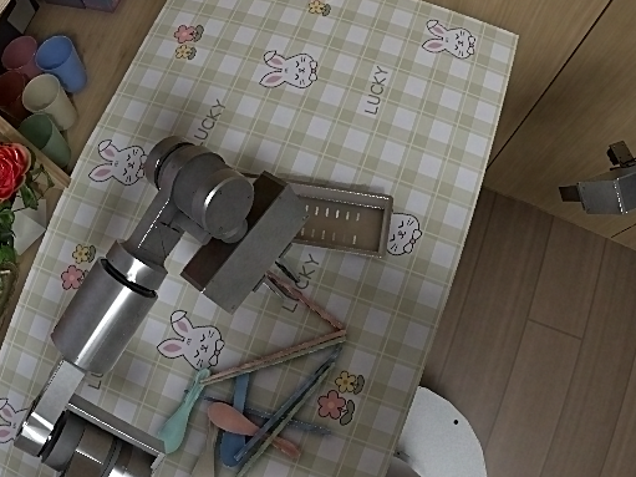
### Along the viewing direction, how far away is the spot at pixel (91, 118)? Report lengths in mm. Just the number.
930

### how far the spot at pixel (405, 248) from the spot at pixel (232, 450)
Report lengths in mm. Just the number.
395

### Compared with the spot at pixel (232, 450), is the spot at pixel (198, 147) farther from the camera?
No.

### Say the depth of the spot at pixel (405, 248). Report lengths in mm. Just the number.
849

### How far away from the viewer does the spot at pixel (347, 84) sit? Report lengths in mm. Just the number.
919

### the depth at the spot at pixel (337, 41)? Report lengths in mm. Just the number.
940

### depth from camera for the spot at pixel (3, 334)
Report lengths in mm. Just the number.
834

